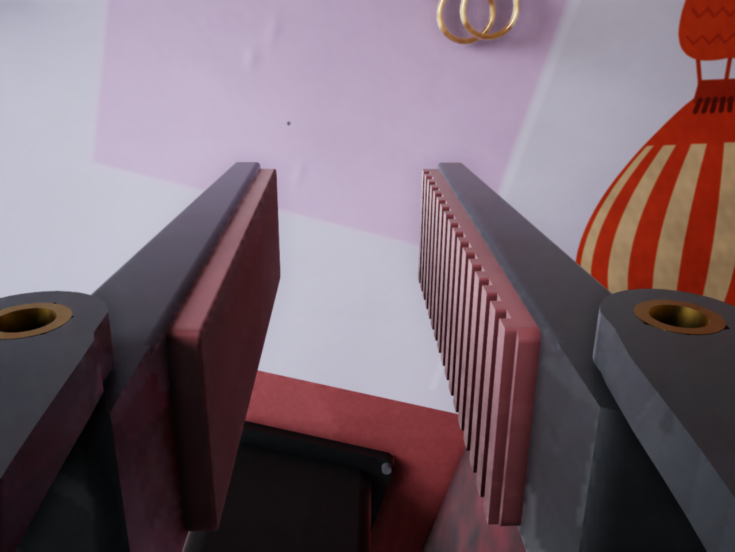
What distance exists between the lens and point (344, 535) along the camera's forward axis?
1.957 feet

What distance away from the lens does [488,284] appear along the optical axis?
0.071 m

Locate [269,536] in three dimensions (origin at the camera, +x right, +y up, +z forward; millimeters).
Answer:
(-82, -219, 573)

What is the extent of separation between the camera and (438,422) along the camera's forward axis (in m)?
0.669

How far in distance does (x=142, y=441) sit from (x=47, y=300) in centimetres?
1.3

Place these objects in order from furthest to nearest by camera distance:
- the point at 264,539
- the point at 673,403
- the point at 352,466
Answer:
the point at 352,466, the point at 264,539, the point at 673,403

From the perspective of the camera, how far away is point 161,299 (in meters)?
0.063

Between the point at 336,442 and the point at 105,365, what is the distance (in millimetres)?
651

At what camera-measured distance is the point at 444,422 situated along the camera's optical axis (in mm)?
669

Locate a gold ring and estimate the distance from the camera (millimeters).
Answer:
(457, 39), 147 millimeters

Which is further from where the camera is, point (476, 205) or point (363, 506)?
point (363, 506)

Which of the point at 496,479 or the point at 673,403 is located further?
the point at 496,479

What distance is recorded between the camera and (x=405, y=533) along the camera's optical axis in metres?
0.731

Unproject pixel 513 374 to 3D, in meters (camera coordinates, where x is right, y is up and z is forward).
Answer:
(0.013, -0.009, 0.061)

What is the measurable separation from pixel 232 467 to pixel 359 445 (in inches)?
24.65

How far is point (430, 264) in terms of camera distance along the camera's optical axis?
112 millimetres

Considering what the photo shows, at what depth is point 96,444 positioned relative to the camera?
45mm

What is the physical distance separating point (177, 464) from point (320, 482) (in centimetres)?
61.2
